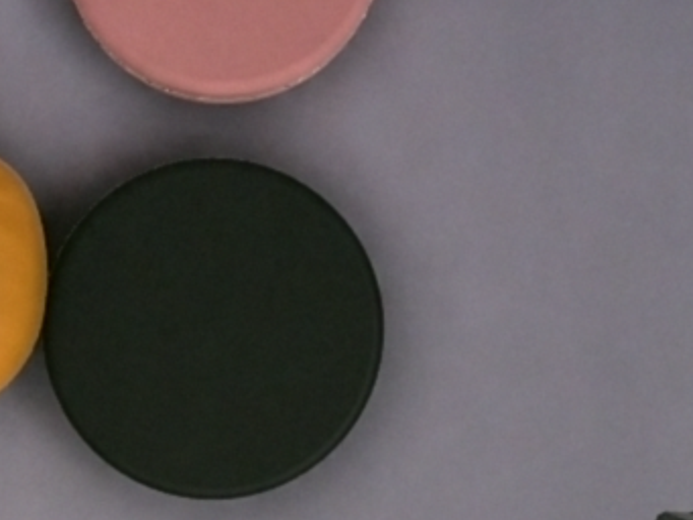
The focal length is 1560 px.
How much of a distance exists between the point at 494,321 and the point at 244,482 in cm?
4.4

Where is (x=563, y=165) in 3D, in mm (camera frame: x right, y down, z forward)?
(31, -13, 227)

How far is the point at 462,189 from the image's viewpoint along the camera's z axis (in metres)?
0.225

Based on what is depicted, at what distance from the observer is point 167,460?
208 mm

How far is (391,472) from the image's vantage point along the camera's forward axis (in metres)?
0.222

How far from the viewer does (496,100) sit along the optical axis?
226 mm

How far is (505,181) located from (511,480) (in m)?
0.043

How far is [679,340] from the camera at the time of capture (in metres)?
0.227

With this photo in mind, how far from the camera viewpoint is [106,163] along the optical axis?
0.221m

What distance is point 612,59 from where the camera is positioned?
228 millimetres

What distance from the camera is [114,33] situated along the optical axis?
8.30 inches

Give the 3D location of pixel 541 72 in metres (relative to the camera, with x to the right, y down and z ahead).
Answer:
(0.028, -0.027, 0.227)

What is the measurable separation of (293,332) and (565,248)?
4.3 cm

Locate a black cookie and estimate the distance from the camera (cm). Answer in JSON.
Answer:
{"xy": [165, 344], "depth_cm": 20.9}

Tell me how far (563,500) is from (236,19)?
0.270 feet
